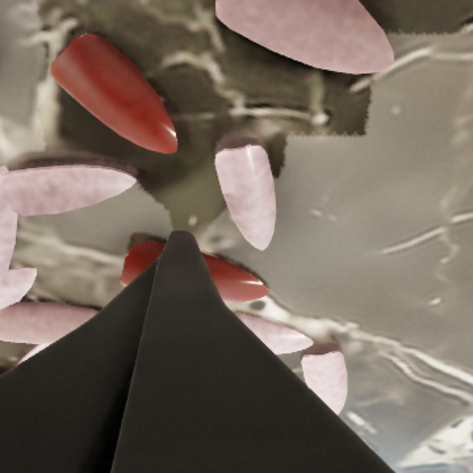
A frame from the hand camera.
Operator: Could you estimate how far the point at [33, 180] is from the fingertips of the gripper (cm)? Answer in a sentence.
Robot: The distance from the fingertips to the point at [33, 180] is 2.8 centimeters.
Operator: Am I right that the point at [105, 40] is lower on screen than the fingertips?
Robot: No.
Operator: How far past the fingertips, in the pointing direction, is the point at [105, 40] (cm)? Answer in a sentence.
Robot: The point at [105, 40] lies ahead of the gripper tips, along the gripper axis, by 0.7 centimeters.
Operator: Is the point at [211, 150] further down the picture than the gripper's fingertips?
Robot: No.
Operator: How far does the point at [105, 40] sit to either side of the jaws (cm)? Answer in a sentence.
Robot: Measured sideways from the fingers, the position of the point at [105, 40] is 0.9 centimeters to the left.
